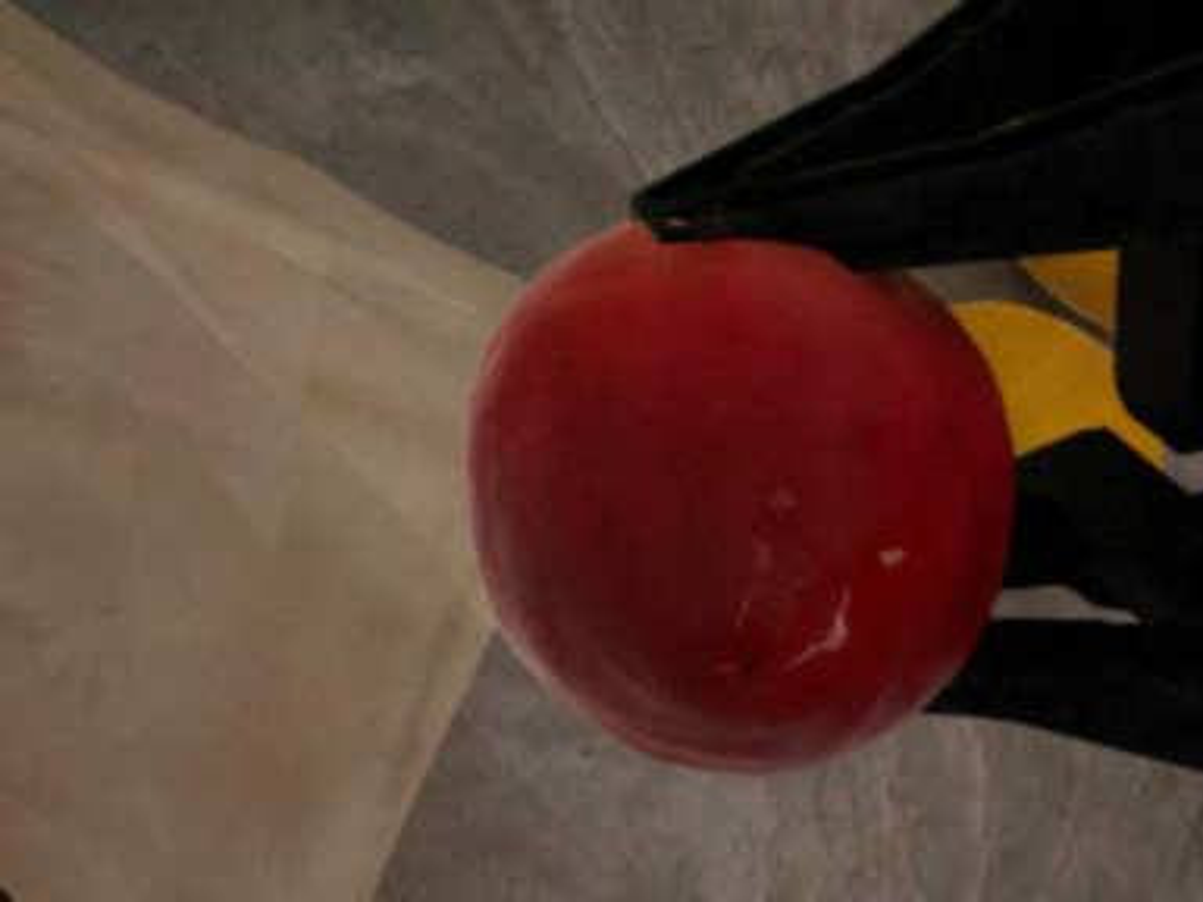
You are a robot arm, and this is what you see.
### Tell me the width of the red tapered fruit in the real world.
5.2 centimeters.

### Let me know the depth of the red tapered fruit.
13.9 centimeters.

